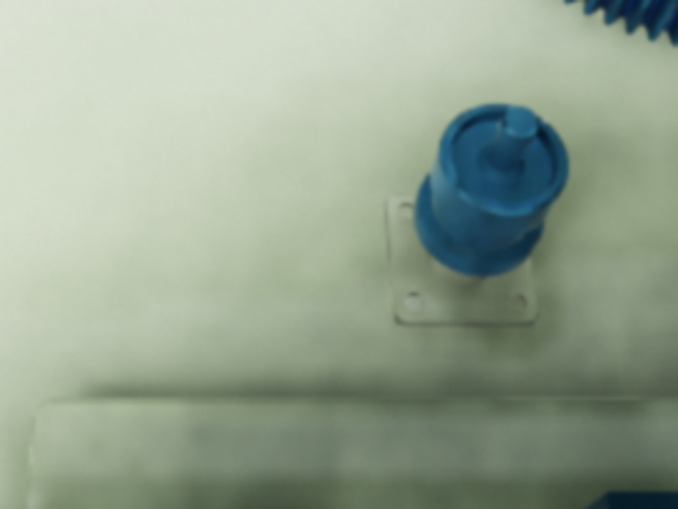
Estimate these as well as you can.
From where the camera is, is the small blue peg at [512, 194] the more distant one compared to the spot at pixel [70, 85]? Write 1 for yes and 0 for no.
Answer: 0
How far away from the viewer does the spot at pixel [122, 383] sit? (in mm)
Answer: 130 millimetres
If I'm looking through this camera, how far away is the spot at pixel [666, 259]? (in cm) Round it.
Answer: 14 centimetres
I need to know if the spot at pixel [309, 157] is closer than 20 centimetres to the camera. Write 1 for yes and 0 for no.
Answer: 1
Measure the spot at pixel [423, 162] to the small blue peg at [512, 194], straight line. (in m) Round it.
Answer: 0.03 metres
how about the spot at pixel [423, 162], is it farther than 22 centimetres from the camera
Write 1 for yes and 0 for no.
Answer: 0
